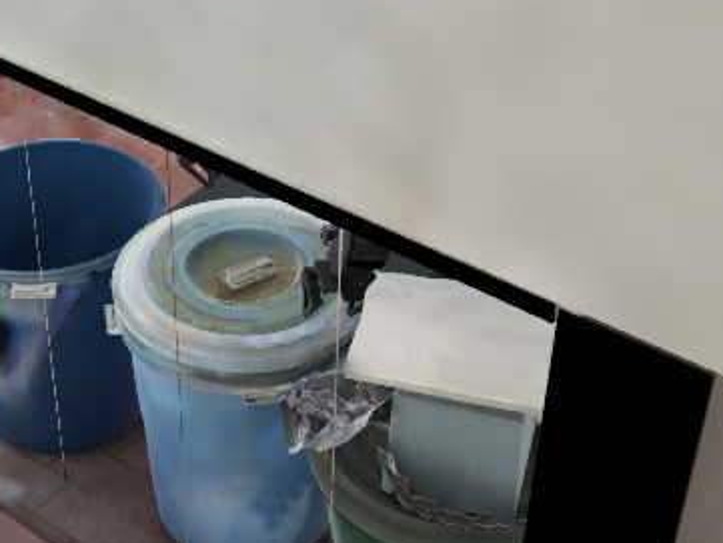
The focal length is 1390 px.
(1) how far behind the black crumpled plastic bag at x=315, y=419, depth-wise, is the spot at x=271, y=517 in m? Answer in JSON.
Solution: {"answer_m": 0.47}
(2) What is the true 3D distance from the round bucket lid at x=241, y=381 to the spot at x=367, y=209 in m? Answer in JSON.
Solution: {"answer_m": 0.71}
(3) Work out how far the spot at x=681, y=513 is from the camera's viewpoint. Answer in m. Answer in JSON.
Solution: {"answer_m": 1.68}
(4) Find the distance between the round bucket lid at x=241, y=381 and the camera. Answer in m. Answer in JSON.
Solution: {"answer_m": 2.35}
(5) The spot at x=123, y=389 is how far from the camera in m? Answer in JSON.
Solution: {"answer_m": 2.87}
